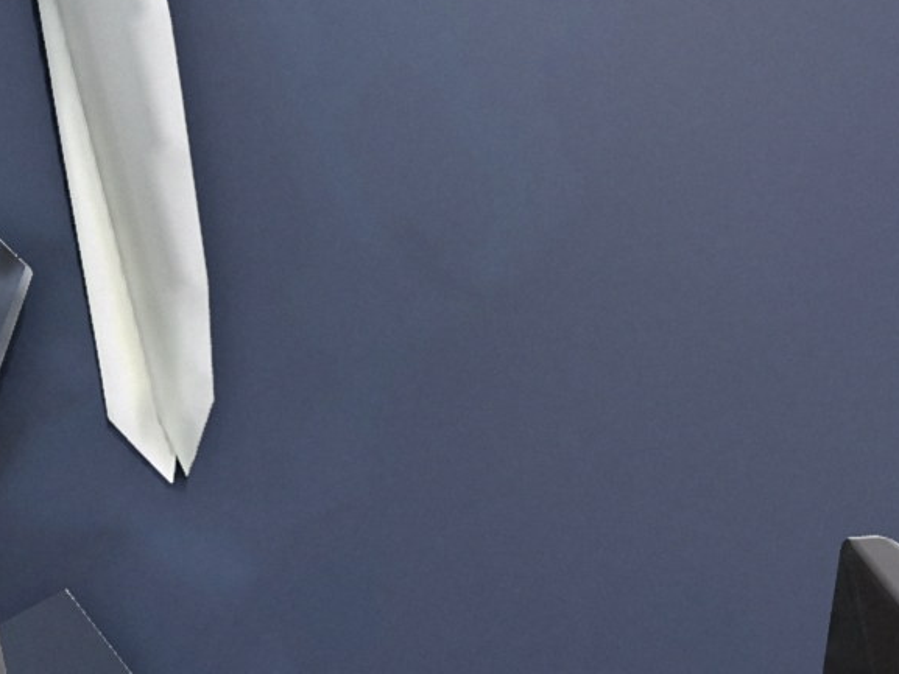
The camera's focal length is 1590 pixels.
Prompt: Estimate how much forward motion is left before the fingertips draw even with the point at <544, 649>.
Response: Approximately 3.8 inches.

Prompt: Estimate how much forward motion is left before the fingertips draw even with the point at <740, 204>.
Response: Approximately 5.6 inches.

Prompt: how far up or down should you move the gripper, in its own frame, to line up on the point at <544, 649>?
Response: It's 4.0 inches down in the gripper's frame.

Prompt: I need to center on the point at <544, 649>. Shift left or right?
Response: That's right.

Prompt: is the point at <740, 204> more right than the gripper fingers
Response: yes

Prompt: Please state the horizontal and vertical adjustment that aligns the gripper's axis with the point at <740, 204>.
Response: Go 2.2 inches right and 1.9 inches down.

